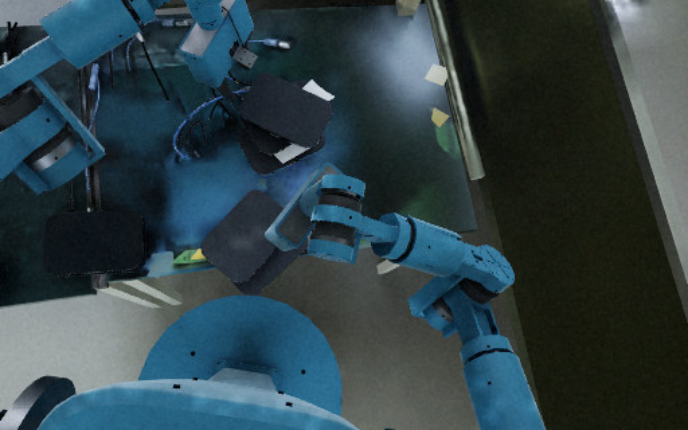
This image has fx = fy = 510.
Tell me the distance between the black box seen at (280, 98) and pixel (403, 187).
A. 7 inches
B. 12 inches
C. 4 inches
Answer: B. 12 inches
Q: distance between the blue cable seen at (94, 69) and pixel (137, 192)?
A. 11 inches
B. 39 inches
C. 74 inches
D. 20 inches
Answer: A. 11 inches
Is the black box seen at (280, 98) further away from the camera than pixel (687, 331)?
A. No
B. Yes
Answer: A. No
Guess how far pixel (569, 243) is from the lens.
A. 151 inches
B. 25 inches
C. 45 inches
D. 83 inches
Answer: C. 45 inches
